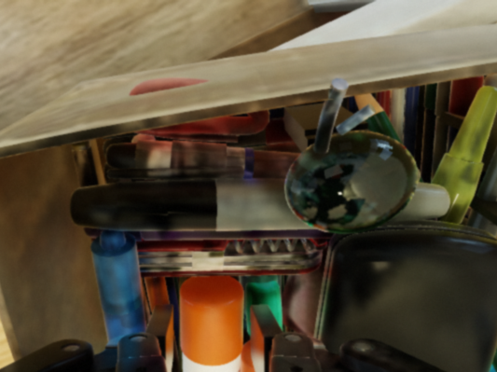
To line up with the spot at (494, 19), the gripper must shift right.
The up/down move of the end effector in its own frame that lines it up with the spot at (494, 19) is 13.4 cm up.
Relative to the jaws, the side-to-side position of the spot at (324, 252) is 4.8 cm to the right.
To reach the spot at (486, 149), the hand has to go right.
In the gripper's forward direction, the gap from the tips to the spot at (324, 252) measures 0.9 cm.
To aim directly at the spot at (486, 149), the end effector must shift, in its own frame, up.
